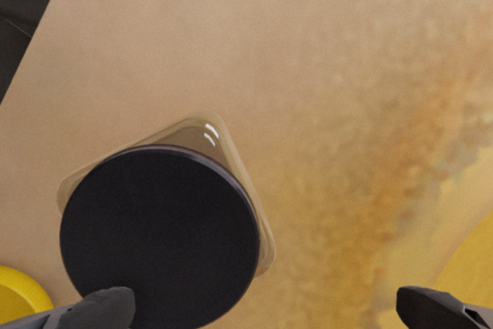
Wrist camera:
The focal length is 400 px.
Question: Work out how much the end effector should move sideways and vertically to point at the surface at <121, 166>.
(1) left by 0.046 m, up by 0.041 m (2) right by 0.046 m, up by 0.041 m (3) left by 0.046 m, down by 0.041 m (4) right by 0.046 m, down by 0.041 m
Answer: 1

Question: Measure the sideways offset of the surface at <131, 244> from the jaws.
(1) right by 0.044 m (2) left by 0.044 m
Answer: 2

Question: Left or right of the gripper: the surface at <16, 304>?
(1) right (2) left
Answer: 2

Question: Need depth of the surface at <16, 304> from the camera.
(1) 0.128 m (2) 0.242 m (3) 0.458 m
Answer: 2

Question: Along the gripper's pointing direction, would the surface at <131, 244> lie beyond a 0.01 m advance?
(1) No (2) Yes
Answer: 2

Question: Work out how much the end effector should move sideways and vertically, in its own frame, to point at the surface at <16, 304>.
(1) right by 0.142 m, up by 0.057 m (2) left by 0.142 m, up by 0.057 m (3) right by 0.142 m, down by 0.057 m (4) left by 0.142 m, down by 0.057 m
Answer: 4

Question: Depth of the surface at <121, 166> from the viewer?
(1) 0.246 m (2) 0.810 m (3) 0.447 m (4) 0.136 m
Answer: 4

